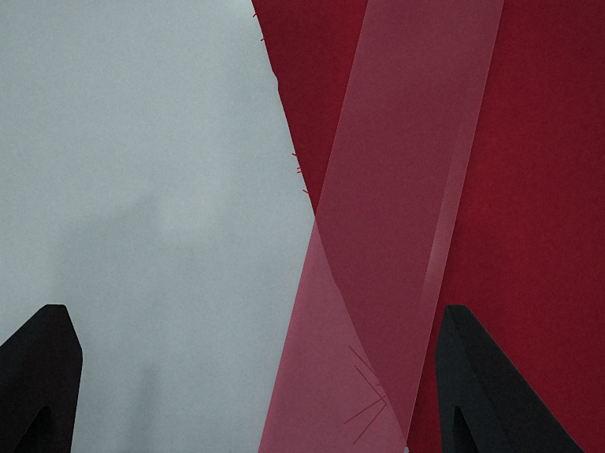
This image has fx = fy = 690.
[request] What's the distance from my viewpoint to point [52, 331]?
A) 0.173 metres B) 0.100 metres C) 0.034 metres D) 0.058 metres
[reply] B)
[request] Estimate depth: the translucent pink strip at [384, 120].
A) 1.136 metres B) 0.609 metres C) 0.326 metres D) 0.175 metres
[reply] D)
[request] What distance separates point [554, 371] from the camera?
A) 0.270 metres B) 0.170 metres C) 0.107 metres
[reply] B)
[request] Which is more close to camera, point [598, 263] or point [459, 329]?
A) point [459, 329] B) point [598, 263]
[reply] A)
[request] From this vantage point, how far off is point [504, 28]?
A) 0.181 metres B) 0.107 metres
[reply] A)
